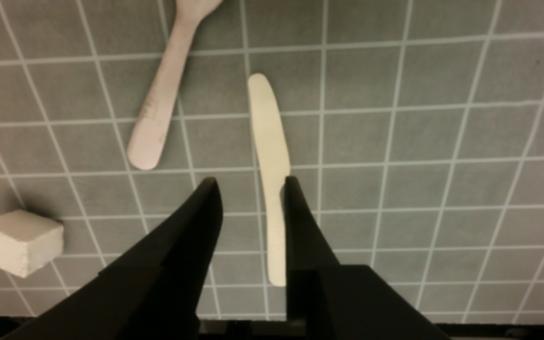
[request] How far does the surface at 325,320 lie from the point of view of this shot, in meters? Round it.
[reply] Estimated at 0.04 meters.
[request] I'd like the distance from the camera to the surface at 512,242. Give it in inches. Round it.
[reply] 7 inches from the camera.
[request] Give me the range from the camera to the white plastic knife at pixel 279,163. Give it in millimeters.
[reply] I'd say 153 millimeters.
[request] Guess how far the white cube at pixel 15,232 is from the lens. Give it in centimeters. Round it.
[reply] The white cube at pixel 15,232 sits about 16 centimeters away.
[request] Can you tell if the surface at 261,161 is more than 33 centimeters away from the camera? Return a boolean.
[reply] False
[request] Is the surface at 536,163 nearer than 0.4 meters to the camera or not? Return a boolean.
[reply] True
